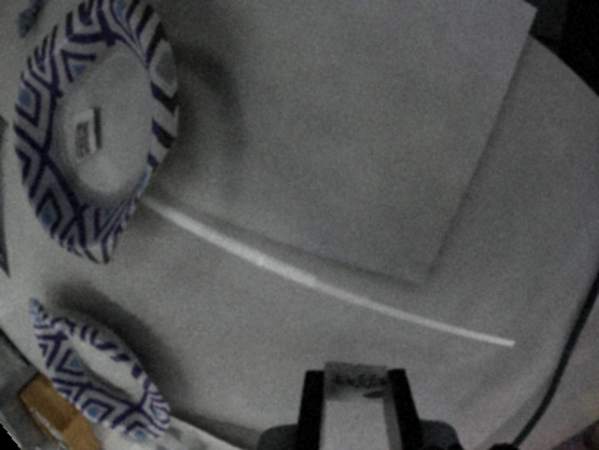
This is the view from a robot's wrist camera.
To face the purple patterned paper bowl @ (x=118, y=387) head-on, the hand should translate 8.5 inches to the left and 4.8 inches down.
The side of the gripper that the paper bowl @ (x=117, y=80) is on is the left.
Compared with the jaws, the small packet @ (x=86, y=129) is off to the left.
